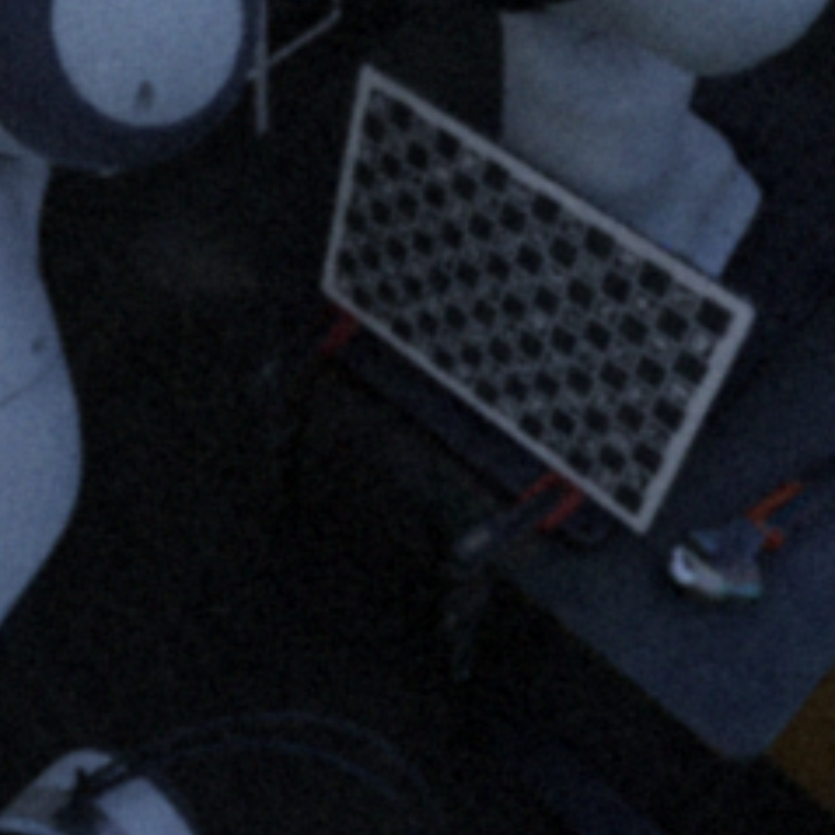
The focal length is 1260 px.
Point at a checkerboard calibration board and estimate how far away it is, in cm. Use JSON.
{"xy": [637, 386], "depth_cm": 77.2}
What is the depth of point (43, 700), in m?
1.606
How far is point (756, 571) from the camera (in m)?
0.809
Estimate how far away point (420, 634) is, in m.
1.525
